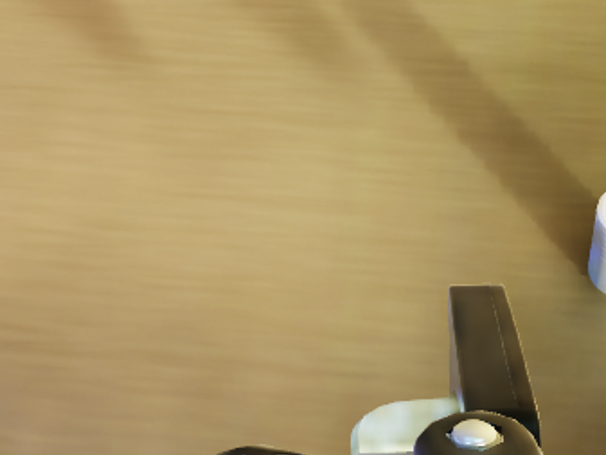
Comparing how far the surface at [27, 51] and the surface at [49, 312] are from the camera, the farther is the surface at [27, 51].
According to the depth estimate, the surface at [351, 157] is 230 millimetres from the camera.
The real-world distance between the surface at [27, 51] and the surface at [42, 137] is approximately 23 millimetres.
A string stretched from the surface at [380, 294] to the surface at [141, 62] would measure 69 millimetres.
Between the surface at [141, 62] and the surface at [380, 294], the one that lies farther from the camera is the surface at [141, 62].
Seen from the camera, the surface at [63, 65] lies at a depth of 249 millimetres.
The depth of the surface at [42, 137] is 239 millimetres.
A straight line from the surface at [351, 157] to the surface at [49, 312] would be 57 millimetres long.
